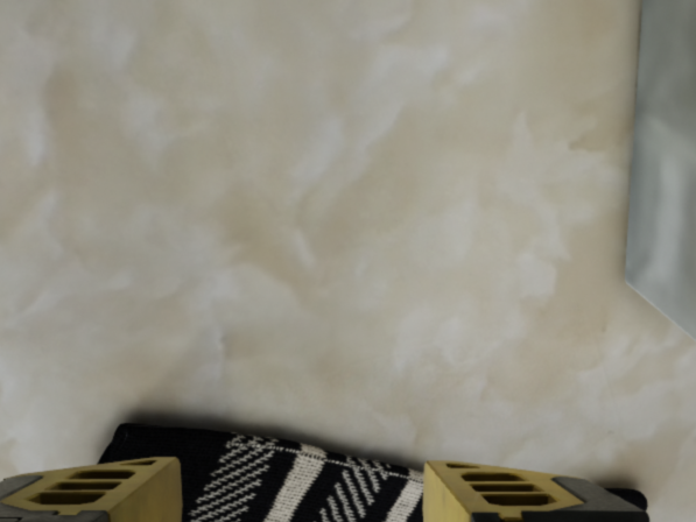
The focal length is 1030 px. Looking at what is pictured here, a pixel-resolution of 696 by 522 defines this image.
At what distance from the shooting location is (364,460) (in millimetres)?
354

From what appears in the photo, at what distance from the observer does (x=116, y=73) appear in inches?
10.62

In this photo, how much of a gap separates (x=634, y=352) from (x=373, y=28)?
168 millimetres

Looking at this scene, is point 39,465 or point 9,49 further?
point 39,465

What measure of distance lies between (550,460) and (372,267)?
0.124m

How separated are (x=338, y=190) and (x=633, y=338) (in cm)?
13.7

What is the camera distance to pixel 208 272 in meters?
0.307

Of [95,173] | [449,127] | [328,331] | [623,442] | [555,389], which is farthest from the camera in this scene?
[623,442]

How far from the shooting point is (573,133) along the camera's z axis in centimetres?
32.7

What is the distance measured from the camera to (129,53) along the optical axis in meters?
0.268

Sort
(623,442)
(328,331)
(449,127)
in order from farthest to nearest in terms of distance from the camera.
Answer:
(623,442), (328,331), (449,127)

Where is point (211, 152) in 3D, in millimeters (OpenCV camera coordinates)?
(-38, -31, 289)

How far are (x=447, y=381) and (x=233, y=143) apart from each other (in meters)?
0.121

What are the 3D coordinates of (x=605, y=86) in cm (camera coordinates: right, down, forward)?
(8.0, -5.4, 32.3)

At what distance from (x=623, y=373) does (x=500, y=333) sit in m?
0.060

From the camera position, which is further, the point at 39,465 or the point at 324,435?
the point at 324,435

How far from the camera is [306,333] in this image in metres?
0.329

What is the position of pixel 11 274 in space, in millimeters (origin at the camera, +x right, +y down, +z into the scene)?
(-94, 4, 286)

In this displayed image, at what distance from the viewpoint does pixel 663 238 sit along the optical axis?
331 mm

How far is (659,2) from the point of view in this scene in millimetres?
303

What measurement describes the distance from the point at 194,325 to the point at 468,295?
0.303 feet

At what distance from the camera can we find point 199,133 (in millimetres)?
285

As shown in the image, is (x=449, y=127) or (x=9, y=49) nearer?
(x=9, y=49)
